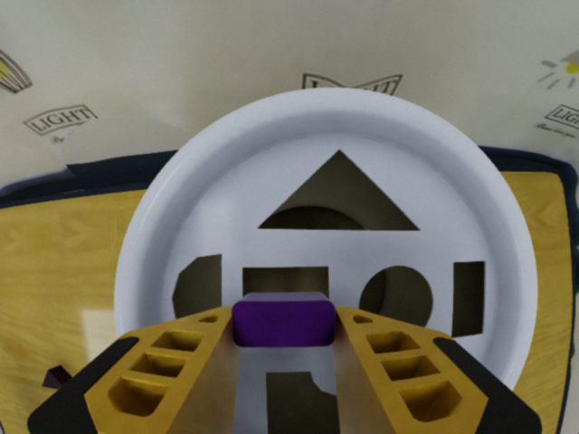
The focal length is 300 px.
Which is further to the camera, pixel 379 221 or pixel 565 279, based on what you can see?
pixel 565 279

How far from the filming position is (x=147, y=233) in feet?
0.34

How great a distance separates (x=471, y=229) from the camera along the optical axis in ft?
0.39

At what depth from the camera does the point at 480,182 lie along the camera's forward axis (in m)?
0.11

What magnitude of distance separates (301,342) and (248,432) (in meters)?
0.07

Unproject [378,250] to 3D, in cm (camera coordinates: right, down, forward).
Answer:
(3.6, 1.3, 11.7)

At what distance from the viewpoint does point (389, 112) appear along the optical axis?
108 millimetres

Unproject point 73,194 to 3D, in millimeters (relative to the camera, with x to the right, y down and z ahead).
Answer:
(-294, -30, 333)

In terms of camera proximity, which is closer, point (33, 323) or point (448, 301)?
point (448, 301)

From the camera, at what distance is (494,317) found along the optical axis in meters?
0.11

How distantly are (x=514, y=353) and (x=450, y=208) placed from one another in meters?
0.07

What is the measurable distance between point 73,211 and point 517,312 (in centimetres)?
45.5

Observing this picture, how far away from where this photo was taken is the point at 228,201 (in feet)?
0.40

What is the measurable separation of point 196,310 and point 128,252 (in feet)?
0.32

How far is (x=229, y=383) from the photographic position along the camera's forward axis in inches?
2.95

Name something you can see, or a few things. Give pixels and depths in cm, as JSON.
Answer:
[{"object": "white bucket lid", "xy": [292, 145], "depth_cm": 12.4}, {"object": "small purple block", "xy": [250, 317], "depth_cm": 7.9}]

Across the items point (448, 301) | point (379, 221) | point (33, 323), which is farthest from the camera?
point (33, 323)

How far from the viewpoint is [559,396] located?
279mm
